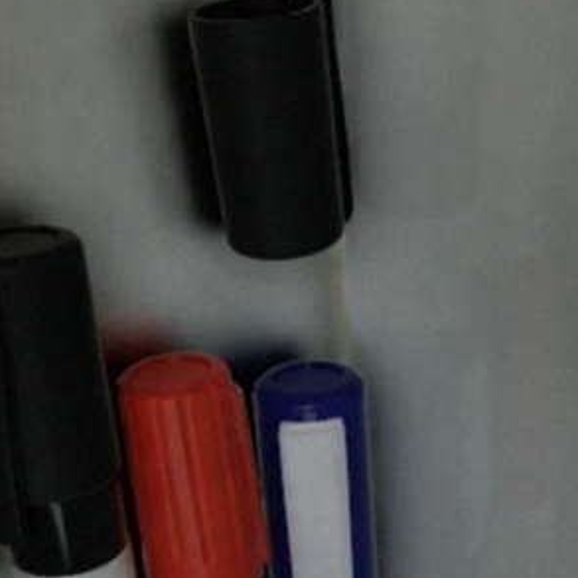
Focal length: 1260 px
Find the distance between the red cap at (156, 397) and the camera. I need it in cm. Use a full sentence.
Answer:
The scene depth at the red cap at (156, 397) is 16.0 cm.
Is it the black cap at (38, 450) or the point at (269, 354) that's farther from the camera? Use a full sentence.
Answer:
Between the black cap at (38, 450) and the point at (269, 354), the greater distance from the camera belongs to the point at (269, 354).
Give me the depth of the point at (462, 434). I need it in cm. Use a full sentence.
Answer:
The point at (462, 434) sits 16.6 cm from the camera.
How far off is the point at (216, 454) from whoever took this picture, in cm? Use a full sentence.
Answer:
The point at (216, 454) lies at roughly 16.3 cm from the camera.
Please report the distance between the lens and the point at (369, 85). I need it in cm. Use a full sentence.
Answer:
The distance between the lens and the point at (369, 85) is 16.5 cm.
Work out how far the point at (249, 72) is from the camera's viewpoint. I need it in cm. Use a full sentence.
Answer:
The point at (249, 72) has a depth from the camera of 15.3 cm.
From the viewpoint of this shot, is the point at (269, 95) under 6 cm away?
Answer:
no
What's the distance to the point at (156, 450) from the camera position, in cm? Use a full sentence.
Answer:
The point at (156, 450) is at a depth of 16.2 cm.
